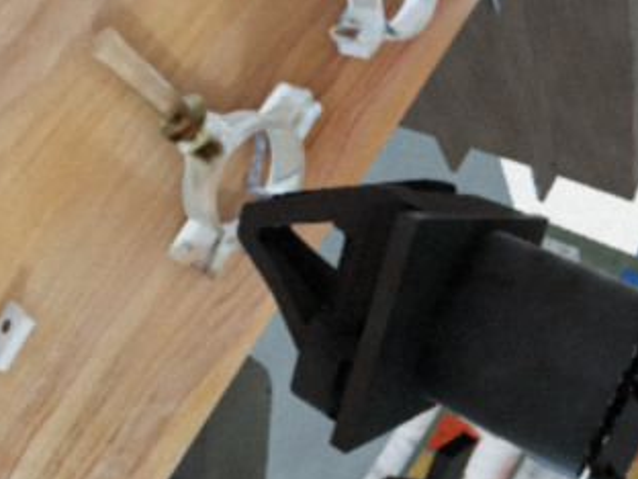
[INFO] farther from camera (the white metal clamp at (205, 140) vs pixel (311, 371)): the white metal clamp at (205, 140)
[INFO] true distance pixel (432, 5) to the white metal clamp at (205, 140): 0.163 meters
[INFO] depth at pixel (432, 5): 0.315 meters
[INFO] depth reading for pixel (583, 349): 0.136 meters
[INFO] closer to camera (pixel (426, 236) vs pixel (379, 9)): pixel (426, 236)
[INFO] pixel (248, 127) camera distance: 0.247 meters
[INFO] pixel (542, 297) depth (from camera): 0.148 meters
